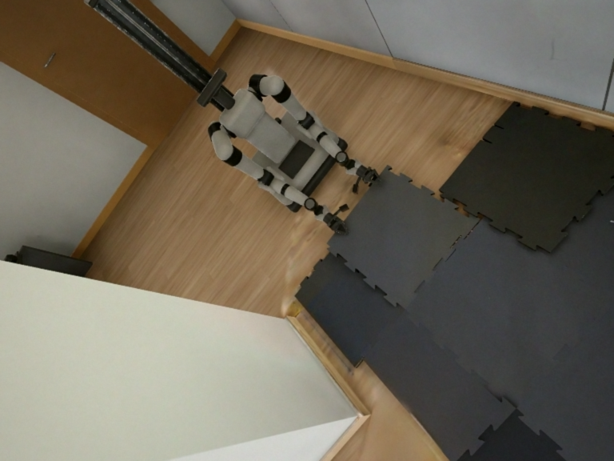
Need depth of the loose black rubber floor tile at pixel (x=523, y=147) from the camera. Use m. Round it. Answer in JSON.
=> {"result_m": 1.3}
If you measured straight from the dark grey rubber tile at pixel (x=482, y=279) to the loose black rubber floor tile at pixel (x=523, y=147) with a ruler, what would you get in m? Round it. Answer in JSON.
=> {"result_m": 0.6}
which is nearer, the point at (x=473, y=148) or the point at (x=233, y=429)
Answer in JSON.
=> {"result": "point at (x=233, y=429)"}
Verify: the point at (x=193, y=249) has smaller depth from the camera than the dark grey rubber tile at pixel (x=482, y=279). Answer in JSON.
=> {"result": false}
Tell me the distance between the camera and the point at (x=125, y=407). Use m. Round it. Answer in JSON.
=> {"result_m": 0.7}
